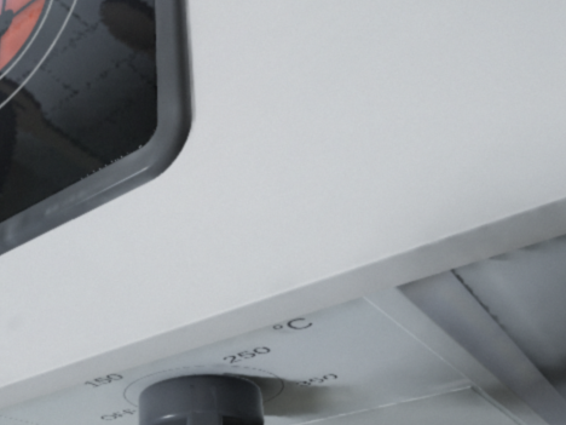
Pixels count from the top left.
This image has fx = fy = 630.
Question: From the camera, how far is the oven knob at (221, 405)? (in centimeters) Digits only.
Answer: 17.9

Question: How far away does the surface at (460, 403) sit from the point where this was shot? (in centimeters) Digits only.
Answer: 24.2

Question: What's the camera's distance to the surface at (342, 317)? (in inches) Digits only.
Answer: 6.3

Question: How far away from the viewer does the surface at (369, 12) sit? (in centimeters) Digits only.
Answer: 14.1

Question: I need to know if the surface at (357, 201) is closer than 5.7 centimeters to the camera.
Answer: No

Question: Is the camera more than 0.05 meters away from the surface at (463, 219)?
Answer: Yes

